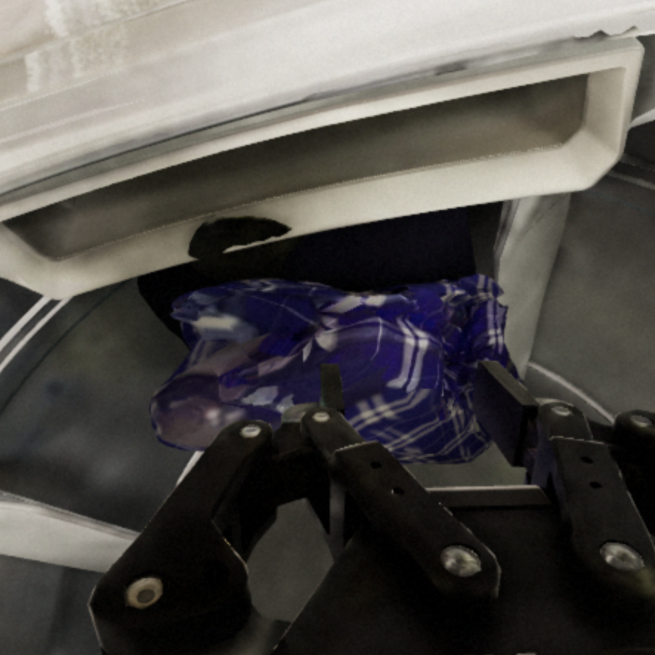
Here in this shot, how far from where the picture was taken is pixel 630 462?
0.113 metres

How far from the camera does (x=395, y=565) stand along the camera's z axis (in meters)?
0.075

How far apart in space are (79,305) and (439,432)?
1.144 ft

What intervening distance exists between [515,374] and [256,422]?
0.299 meters

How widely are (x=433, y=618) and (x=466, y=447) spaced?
0.312 metres

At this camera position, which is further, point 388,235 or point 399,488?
point 388,235

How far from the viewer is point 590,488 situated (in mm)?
84

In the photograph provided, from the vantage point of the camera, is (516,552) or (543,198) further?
(543,198)

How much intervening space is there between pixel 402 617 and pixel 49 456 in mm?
481

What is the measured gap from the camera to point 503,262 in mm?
361

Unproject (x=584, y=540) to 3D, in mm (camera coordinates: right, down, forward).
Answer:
(42, 35, 71)

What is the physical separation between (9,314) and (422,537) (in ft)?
1.382

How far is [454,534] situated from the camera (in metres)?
0.072

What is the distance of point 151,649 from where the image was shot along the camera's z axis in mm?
64

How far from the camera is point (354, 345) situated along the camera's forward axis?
0.264 meters

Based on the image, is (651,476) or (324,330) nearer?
(651,476)

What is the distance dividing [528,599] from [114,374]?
497mm

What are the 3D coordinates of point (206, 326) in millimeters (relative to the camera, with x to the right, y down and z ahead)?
(-69, 0, 254)

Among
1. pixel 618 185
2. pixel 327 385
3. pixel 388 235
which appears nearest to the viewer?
pixel 327 385

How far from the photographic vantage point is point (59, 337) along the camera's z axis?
42.2 centimetres

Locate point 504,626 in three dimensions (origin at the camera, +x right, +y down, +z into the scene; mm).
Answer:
(26, 44, 64)

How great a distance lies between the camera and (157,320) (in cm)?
49.9

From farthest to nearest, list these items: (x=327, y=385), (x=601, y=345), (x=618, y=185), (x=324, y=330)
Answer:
1. (x=601, y=345)
2. (x=618, y=185)
3. (x=324, y=330)
4. (x=327, y=385)
